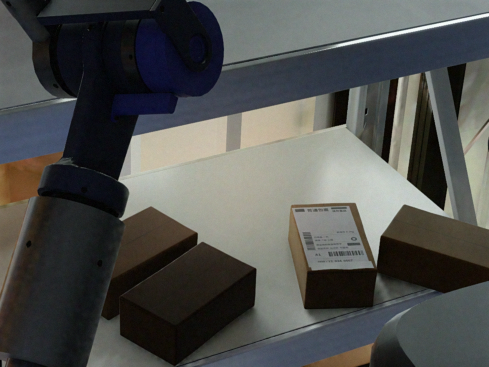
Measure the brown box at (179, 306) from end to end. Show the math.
True size: about 16.0 cm
Edge pixels: (132, 342), (241, 260)
Apparent size = sqrt((241 - 132)^2 + (342 - 260)^2) = 136 px
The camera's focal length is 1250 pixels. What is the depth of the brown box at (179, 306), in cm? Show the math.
Depth = focal length * true size / apparent size = 1250 * 16.0 / 136 = 147.1 cm
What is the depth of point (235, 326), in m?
1.46
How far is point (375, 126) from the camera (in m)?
1.90
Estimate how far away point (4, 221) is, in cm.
162.2
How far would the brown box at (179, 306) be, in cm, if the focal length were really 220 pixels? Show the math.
Depth = focal length * true size / apparent size = 220 * 16.0 / 136 = 25.9 cm
